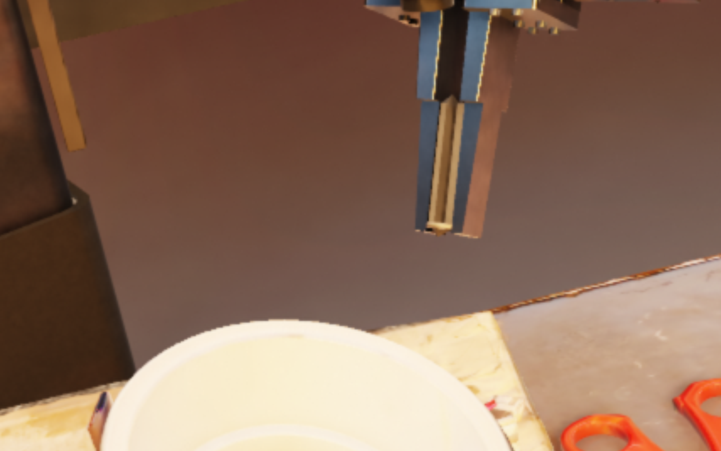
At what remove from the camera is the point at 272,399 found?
0.583 meters

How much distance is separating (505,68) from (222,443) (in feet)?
0.511

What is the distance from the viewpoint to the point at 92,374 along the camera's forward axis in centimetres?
115.8

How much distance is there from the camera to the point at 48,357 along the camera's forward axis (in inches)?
44.83

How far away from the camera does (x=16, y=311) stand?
111.9 cm

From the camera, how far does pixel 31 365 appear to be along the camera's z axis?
3.722 ft

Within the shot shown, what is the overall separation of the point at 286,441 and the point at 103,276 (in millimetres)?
578

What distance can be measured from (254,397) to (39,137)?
0.558 metres

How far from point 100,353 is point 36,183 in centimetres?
12.1

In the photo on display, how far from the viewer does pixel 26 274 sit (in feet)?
3.658

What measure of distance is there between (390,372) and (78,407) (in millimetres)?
335

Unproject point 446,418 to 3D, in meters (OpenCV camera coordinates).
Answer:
(0.027, 0.060, 0.569)

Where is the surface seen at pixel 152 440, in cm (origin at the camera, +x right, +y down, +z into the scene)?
(-6.3, 6.5, 55.0)

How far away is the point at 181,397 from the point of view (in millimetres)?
562

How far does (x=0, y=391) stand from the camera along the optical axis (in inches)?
44.44

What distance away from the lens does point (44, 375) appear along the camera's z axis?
3.744 ft

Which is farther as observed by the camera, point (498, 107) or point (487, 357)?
point (487, 357)

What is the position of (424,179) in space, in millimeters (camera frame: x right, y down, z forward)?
(21, -15, 606)

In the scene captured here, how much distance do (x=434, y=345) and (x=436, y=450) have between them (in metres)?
0.297
